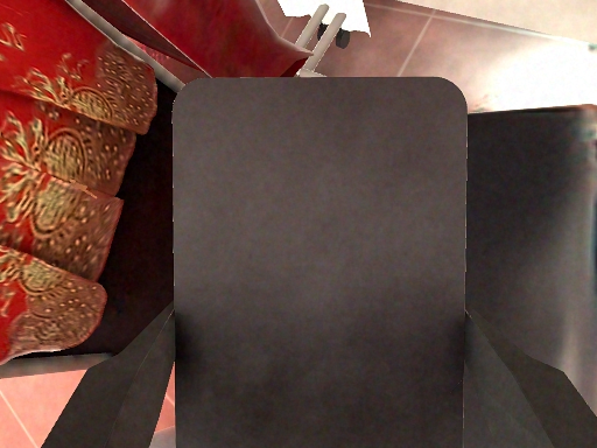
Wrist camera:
Estimate the true distance between the point at 152,19 and the point at 287,390. I need it in centimetres.
34.7 centimetres
In this picture, how far from the camera is the point at 287,390, in centimetres?
10.1 centimetres
How far into the scene is the point at 267,30, counting from the camera, in centimetres?
46.5 centimetres
Which one is farther, camera-wise: the point at 576,230 or the point at 456,230?
the point at 576,230
What's the distance from my viewpoint to the point at 404,432, in centimetres?
10.1 centimetres
From the camera's point of view, is the point at 152,19 or the point at 53,112 farther away?
the point at 152,19
